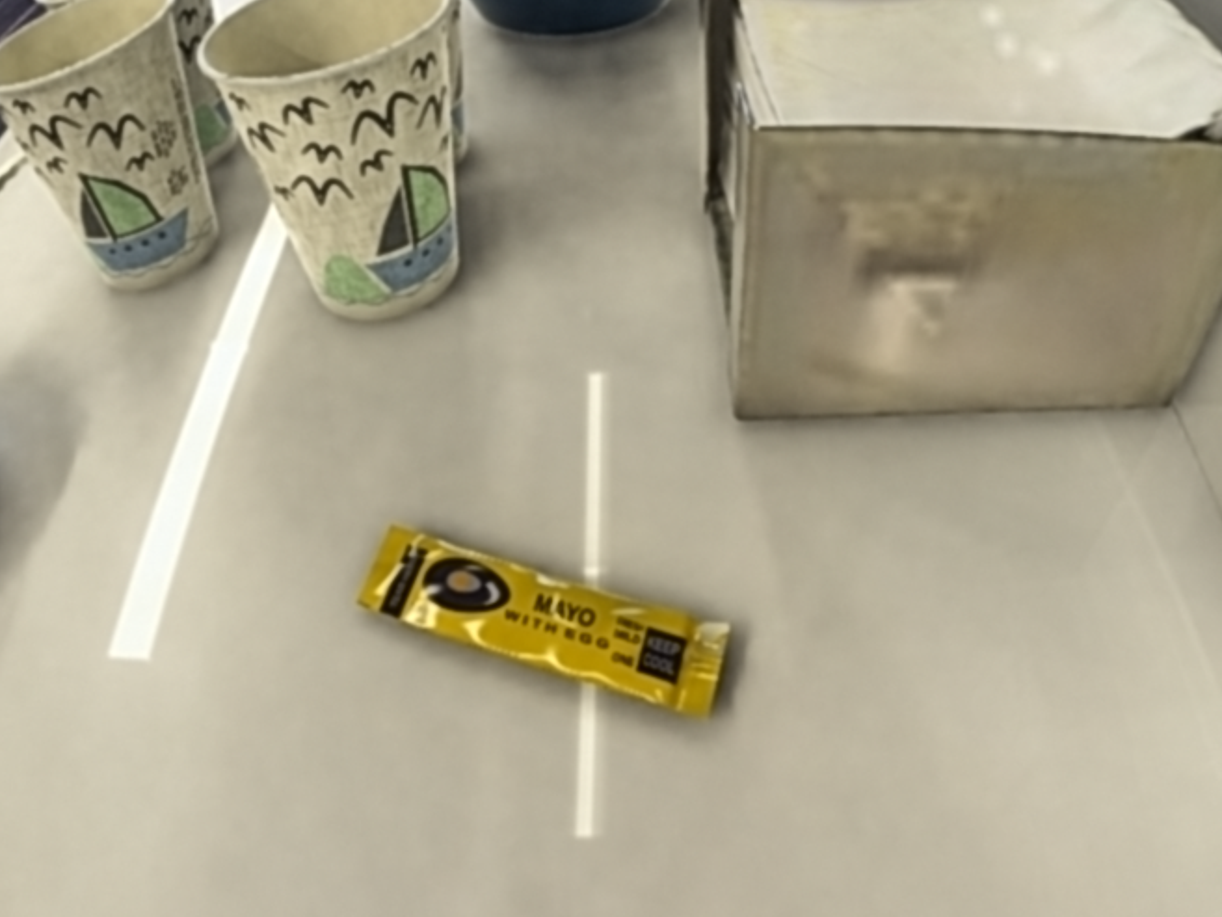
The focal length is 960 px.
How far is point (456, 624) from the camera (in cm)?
26.2
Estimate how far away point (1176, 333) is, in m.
0.26
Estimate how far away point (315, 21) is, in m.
0.33
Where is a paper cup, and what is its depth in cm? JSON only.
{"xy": [348, 92], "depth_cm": 27.5}
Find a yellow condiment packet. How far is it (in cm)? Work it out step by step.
Position in the image: (439, 583)
Endpoints: (531, 663), (556, 578)
Size in the image = sqrt((556 - 531)**2 + (663 - 578)**2) = 89 px
Real size ~ 2.5 cm
Distance from the camera = focal length * real size / size in the image = 960 * 2.5 / 89 = 27.0 cm
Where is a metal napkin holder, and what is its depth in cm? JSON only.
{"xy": [1122, 242], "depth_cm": 24.0}
